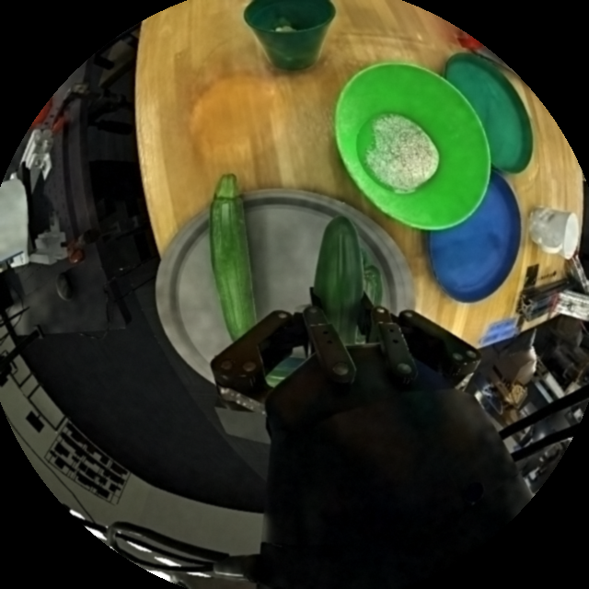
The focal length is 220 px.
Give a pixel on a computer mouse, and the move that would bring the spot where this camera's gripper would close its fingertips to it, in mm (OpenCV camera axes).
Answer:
(61, 286), offset (-457, -17, 52)

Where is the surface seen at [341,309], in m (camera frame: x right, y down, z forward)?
(0.032, 0.010, 0.145)

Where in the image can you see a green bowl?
[462, 198]

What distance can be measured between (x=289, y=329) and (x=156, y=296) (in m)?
0.235

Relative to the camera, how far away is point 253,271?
24.7cm

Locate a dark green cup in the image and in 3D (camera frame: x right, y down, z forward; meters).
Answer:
[290,50], at (-0.004, -0.215, 0.101)

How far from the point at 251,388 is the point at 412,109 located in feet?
0.911

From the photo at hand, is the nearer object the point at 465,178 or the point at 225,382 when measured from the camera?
the point at 225,382

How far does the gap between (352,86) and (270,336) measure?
198 millimetres

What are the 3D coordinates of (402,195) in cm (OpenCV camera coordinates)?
(11.4, -10.4, 19.1)

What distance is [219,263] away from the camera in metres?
0.201

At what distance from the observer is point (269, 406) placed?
0.230 ft

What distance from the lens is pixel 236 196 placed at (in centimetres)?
18.3

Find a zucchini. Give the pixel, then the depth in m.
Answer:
[224, 219], 0.183 m

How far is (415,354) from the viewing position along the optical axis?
119 millimetres

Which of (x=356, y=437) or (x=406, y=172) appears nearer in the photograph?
(x=356, y=437)

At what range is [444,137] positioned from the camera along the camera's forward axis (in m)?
0.147

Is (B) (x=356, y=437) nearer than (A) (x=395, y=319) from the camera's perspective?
Yes

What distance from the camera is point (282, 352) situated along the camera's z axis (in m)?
0.127

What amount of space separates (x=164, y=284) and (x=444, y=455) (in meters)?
0.306

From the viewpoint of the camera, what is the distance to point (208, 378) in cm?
32.3
